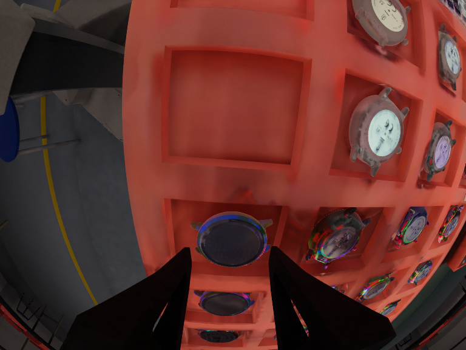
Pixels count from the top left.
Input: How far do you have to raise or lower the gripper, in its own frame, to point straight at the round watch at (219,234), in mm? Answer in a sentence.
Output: The round watch at (219,234) is 10 mm up.
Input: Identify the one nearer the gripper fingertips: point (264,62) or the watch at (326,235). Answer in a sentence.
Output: It would be the watch at (326,235).
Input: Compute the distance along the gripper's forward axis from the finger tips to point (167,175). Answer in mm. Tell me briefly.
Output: 7 mm from the fingertips.
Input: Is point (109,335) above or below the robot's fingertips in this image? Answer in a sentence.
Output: In the image, point (109,335) is below the robot's fingertips.
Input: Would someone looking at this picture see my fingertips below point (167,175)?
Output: Yes.
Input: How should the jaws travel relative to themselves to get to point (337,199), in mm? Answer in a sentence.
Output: It's 62 mm to the right, 31 mm up and 8 mm forward.
